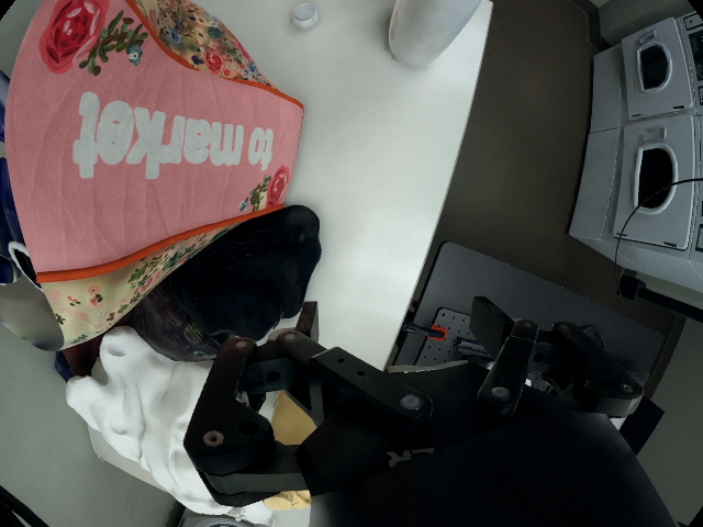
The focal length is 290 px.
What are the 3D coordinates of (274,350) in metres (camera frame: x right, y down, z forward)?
(-0.030, 0.034, 0.109)

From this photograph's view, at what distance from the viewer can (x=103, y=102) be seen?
0.419ft

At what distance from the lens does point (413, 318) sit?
1.940 feet

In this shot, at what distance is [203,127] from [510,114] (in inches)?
64.81

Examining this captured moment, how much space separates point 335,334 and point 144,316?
0.34m

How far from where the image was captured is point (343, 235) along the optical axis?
488mm

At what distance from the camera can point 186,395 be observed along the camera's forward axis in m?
0.38

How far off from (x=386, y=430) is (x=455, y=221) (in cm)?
147.9

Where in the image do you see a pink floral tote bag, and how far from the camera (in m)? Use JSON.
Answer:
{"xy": [123, 82], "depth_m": 0.135}

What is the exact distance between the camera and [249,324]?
1.368 feet

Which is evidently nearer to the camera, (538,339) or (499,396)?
(499,396)

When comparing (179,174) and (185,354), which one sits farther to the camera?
(185,354)

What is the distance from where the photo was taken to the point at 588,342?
9.0 centimetres

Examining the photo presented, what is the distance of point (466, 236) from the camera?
144.4 cm

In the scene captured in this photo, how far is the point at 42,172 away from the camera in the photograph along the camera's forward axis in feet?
0.33

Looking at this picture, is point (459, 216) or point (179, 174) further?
point (459, 216)

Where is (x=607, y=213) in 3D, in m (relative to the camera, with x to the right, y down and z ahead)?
(1.349, -0.263, 1.119)

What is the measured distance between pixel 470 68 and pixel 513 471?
23.81 inches
